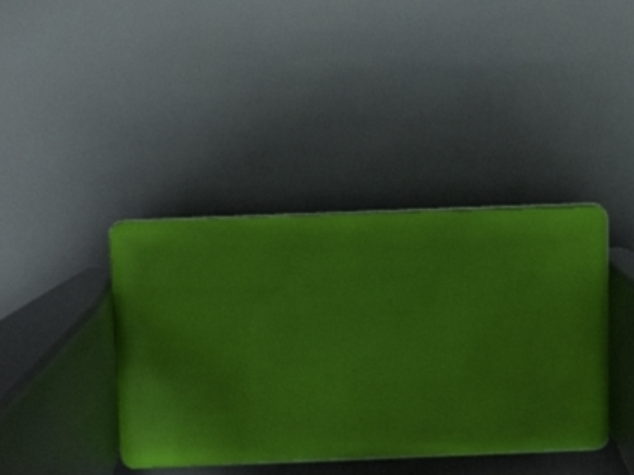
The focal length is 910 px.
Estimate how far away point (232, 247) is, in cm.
9.9
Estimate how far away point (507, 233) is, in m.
0.099
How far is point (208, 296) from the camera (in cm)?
9.9
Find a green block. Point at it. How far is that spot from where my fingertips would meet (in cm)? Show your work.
Where the fingertips would meet: at (342, 299), depth ≈ 11.2 cm
Green block: at (514, 284), depth ≈ 10.0 cm
Ahead = object depth - fingertip depth = 10.0 - 11.2 = -1.2 cm
Right of the fingertips ≈ 1.8 cm
Down from the fingertips ≈ -0.2 cm
Straight-line distance = √(ahead² + right² + down²) = √((-1.2)² + 1.8² + (-0.2)²) = 2.2 cm
